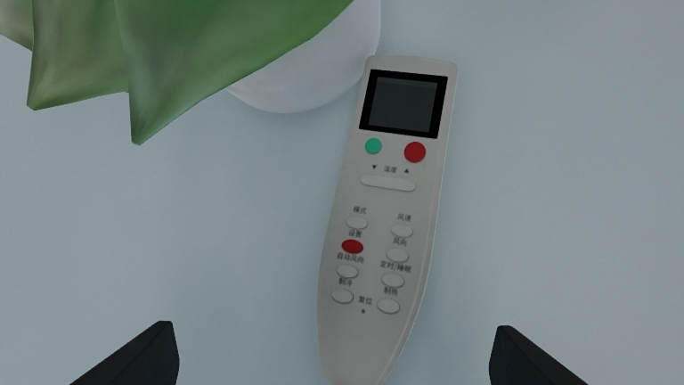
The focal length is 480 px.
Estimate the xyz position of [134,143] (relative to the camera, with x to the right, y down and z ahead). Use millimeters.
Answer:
(-35, -8, 81)

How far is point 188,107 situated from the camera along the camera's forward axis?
0.279 ft

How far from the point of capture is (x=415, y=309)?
0.561 feet

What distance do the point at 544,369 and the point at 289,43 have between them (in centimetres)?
7.9

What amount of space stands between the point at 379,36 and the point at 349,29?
0.172 feet

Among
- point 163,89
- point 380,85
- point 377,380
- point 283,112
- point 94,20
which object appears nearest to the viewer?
point 163,89

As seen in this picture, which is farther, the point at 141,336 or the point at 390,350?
the point at 390,350

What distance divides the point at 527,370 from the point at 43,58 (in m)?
0.12

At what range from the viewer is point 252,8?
0.10 metres

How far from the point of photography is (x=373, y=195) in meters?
0.18

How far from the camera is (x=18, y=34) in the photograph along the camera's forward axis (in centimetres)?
11.0

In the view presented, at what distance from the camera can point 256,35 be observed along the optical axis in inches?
3.82

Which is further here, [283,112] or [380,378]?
[283,112]

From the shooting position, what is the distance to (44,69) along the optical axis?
0.334 ft

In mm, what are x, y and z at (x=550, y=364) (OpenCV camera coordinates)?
(38, 31, 87)

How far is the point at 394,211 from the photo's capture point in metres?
0.18

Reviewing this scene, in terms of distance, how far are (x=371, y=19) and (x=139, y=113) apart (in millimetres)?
122

